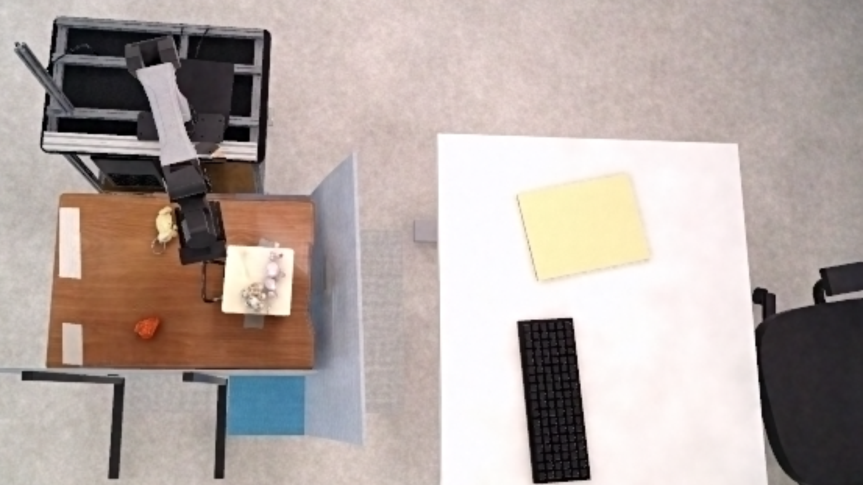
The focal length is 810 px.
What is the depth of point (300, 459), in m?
2.460
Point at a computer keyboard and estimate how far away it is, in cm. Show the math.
Location: (548, 379)
Endpoints: (545, 320), (562, 481)
Apparent size = √((562 - 545)² + (481 - 320)²) = 162 px
Actual size ≈ 35.6 cm
Depth = focal length × actual size / apparent size = 810 × 35.6 / 162 = 178.0 cm
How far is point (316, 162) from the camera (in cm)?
264.4
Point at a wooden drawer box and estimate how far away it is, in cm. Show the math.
Location: (252, 259)
Endpoints: (254, 327), (261, 238)
Apparent size = √((261 - 254)² + (327 - 238)²) = 89 px
Actual size ≈ 20.7 cm
Depth = focal length × actual size / apparent size = 810 × 20.7 / 89 = 188.4 cm
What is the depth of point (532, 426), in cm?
181.4
